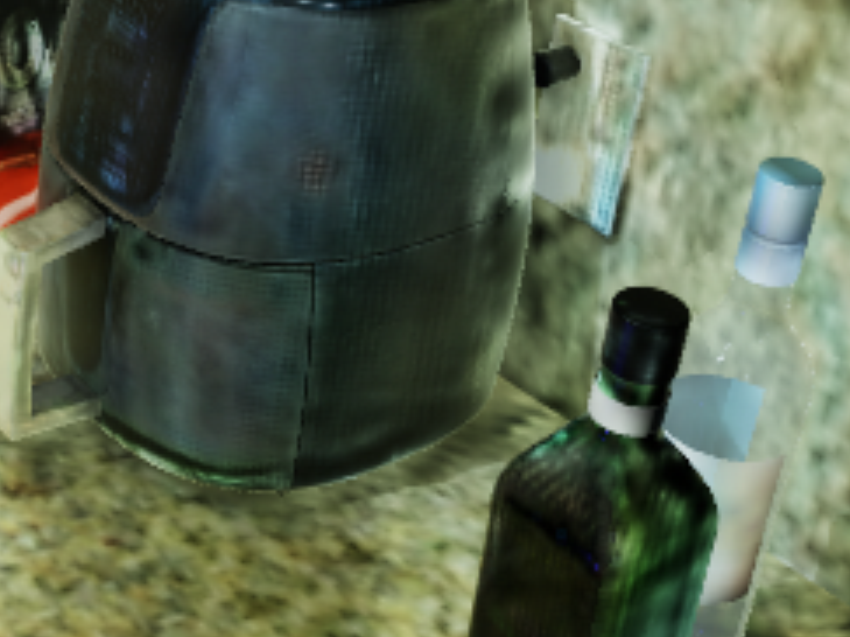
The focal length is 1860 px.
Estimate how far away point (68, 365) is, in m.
1.137
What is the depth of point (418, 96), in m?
1.004
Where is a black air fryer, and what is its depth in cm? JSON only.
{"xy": [344, 68], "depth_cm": 97.6}
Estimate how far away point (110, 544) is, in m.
1.063
